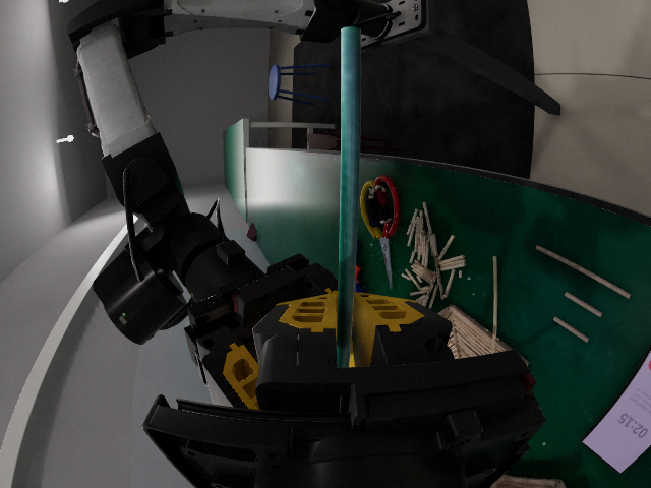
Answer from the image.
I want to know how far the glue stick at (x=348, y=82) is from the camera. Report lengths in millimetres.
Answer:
89
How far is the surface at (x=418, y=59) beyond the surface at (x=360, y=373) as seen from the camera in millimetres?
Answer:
1151
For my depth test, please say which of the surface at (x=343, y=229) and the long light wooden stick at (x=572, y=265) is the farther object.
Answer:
long light wooden stick at (x=572, y=265)
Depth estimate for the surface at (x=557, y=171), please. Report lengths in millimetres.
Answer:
721
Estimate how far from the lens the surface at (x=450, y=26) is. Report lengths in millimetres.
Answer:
966
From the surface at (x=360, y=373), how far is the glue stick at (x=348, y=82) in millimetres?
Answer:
92
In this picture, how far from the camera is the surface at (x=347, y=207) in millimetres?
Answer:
107
